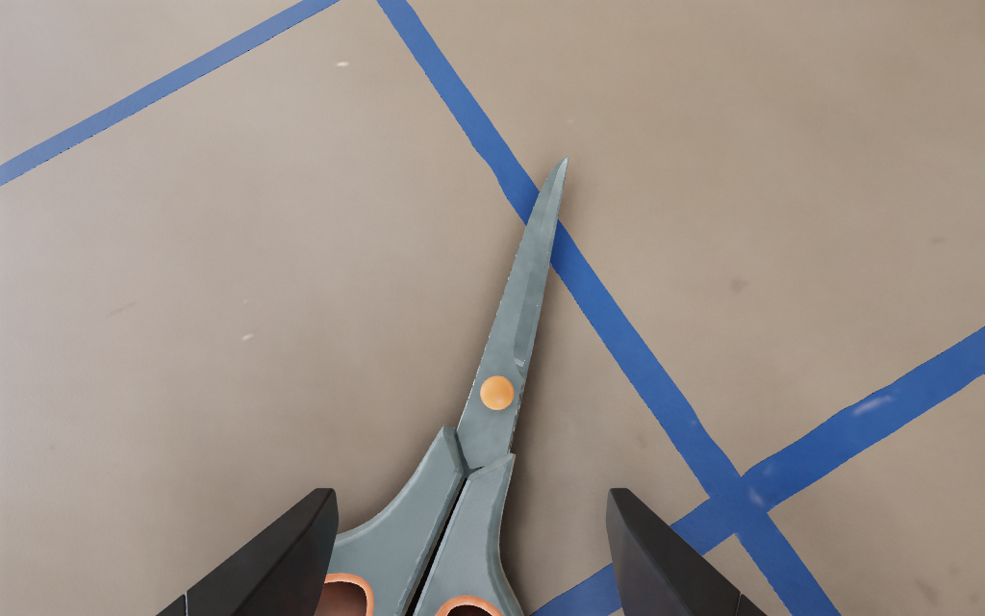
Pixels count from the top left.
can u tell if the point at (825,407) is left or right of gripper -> right
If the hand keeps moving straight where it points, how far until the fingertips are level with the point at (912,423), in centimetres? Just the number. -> 2.7
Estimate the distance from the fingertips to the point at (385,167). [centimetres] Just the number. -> 12.3
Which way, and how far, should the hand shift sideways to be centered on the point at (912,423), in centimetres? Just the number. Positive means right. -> 12.0
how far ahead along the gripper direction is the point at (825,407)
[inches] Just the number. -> 1.3
